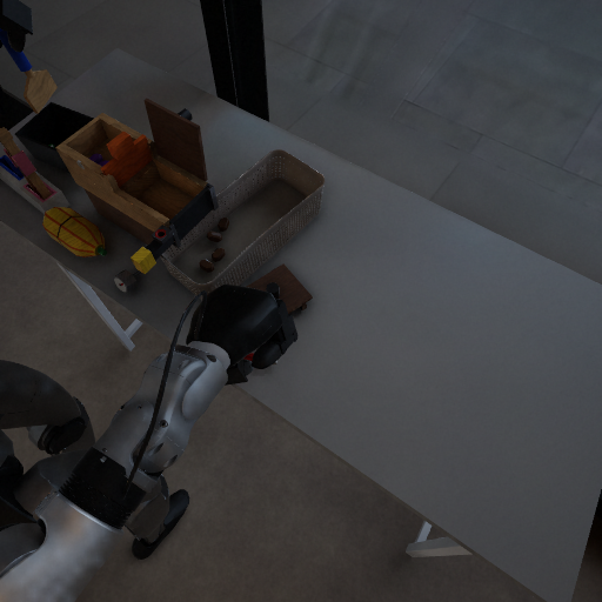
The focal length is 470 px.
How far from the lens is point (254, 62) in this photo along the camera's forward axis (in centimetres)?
84.1

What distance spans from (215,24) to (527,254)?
1.958 ft

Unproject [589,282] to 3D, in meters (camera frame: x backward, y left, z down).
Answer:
(-0.645, -0.398, -0.025)

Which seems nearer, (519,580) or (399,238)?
(519,580)

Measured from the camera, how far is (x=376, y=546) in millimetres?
1148

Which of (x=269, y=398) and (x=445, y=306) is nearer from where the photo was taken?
(x=269, y=398)

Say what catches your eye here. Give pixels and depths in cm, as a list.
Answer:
- yellow pod (69, 235): 62.9 cm
- board (125, 148): 56.6 cm
- blue handled utensil (40, 95): 58.5 cm

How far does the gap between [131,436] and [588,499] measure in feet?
1.579

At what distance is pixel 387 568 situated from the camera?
3.692 ft

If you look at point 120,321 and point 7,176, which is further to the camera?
point 120,321

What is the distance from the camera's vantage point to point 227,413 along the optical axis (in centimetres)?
130.8

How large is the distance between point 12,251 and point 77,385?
57.2 cm

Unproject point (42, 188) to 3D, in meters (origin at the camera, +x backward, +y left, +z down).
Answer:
(-0.669, 0.368, -0.160)

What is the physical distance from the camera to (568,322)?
2.019 feet

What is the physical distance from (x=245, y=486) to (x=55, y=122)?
0.929m

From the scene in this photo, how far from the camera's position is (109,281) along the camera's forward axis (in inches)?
25.39

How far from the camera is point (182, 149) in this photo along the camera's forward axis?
569mm

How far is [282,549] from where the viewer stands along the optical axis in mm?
1144
